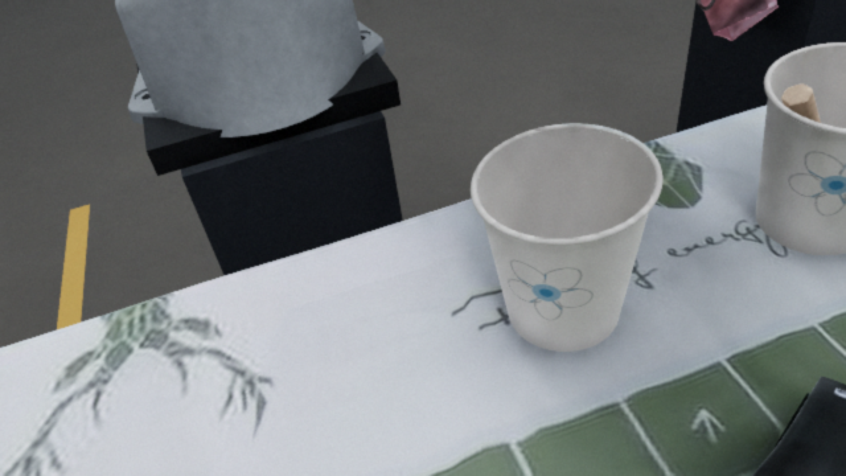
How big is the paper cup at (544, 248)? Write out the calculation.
Actual size ≈ 9.7 cm
Edge pixels: (517, 331), (586, 124)
Size in pixels = √((586 - 517)² + (331 - 124)²) = 218 px
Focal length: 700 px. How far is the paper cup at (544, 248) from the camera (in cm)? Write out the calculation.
Distance from the camera = focal length × actual size / size in pixels = 700 × 9.7 / 218 = 31.1 cm
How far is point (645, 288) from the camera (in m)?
0.337
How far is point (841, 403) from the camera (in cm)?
23.8
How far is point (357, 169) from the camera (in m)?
0.501
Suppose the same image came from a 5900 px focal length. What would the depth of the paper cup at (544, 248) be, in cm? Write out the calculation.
Distance from the camera = focal length × actual size / size in pixels = 5900 × 9.7 / 218 = 262.5 cm
